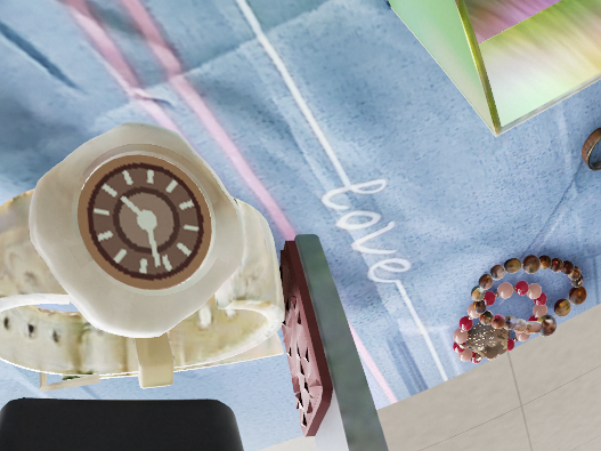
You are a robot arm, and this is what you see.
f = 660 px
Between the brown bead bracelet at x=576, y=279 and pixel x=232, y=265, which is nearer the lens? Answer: That would be pixel x=232, y=265.
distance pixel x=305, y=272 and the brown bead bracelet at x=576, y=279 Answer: About 9.8 inches, straight-line.
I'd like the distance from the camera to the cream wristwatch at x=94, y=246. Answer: Its depth is about 4.4 inches.
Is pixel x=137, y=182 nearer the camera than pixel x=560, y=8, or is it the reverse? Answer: I'd say pixel x=137, y=182.
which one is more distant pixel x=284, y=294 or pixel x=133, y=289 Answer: Pixel x=284, y=294 is more distant.
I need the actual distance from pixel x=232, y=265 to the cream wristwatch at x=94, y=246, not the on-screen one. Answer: Looks like 1.1 inches.
